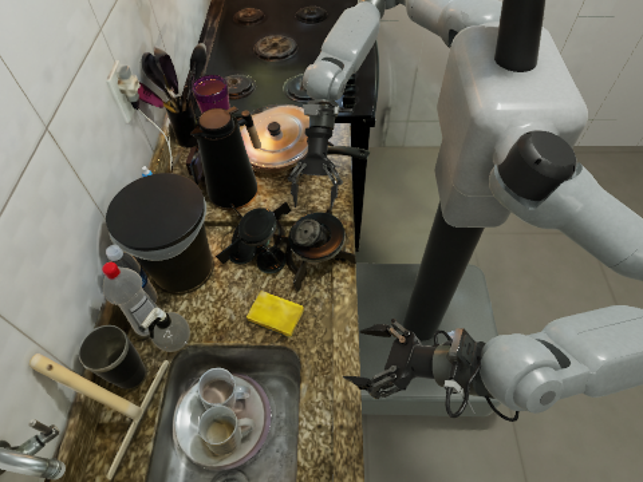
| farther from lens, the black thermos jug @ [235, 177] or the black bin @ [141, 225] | the black thermos jug |
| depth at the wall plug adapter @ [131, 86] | 107.5 centimetres |
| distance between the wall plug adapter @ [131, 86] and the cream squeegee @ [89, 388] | 68.6 centimetres |
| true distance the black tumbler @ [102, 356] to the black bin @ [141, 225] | 29.1 centimetres |
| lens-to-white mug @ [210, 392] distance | 110.5 centimetres |
